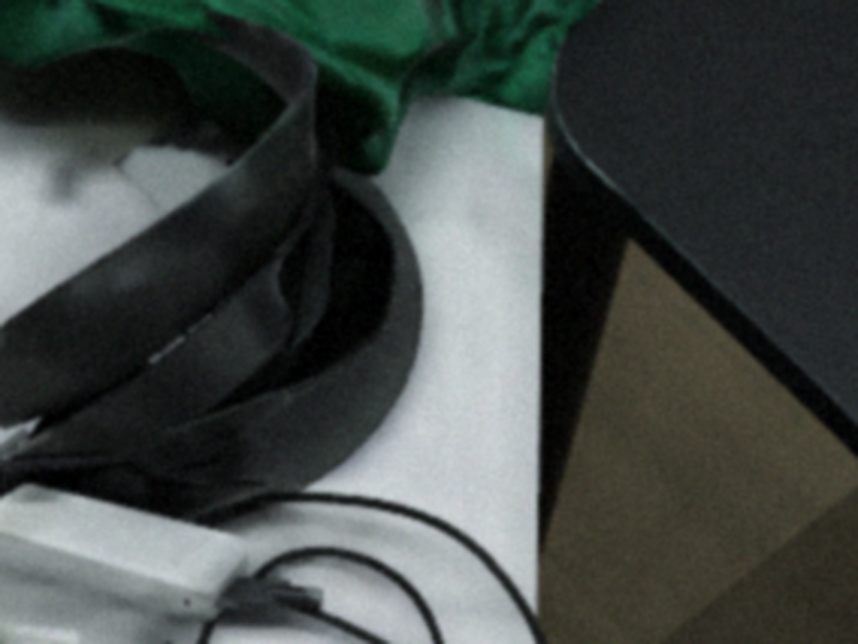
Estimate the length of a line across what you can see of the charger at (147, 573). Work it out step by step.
Actual size ≈ 3.4 cm
Opposite edges: (139, 604), (164, 517)
Size in pixels = sqrt((164 - 139)^2 + (604 - 517)^2) = 91 px
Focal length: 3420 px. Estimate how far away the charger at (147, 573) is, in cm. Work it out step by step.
Distance from the camera = focal length * actual size / size in pixels = 3420 * 3.4 / 91 = 127.8 cm
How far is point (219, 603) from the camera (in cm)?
123.2
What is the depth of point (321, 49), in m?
1.258
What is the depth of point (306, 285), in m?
1.296
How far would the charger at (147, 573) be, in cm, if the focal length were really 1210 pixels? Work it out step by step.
Distance from the camera = focal length * actual size / size in pixels = 1210 * 3.4 / 91 = 45.2 cm
